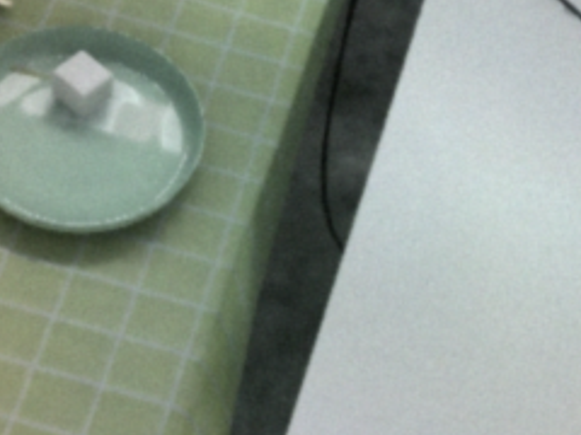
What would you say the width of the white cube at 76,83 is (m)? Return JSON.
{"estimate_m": 0.041}
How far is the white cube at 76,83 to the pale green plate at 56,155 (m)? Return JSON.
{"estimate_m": 0.056}
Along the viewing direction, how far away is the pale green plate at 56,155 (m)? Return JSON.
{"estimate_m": 0.997}
